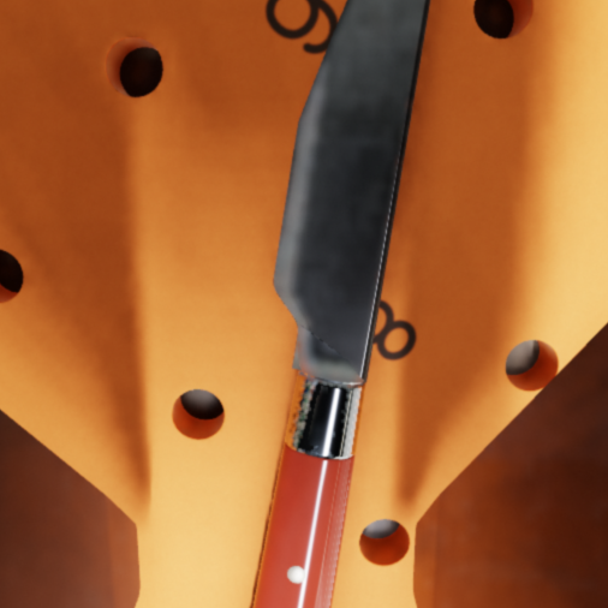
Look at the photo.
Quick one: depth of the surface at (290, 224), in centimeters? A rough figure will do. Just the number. 11
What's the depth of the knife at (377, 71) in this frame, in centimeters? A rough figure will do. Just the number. 10
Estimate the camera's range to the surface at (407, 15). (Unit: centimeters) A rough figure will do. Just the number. 10
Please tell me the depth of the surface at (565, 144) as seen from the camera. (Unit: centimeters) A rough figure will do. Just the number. 11
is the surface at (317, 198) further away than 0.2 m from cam Nope.
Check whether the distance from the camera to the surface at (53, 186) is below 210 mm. Yep.
